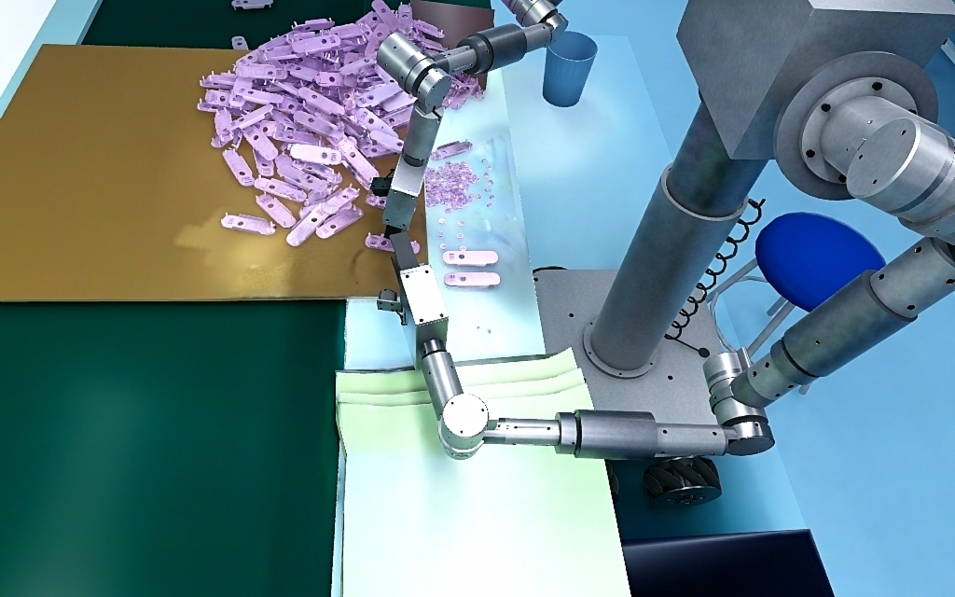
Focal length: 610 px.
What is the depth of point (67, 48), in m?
1.306
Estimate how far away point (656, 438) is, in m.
0.727
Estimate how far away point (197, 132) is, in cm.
119.3
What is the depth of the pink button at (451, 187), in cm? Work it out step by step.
Actual span ~ 8.4 cm
Opposite edges: (425, 187), (469, 187)
Apparent span = 469 - 425 = 44 px
Depth = focal length * actual span / apparent span = 610 * 8.4 / 44 = 116.5 cm
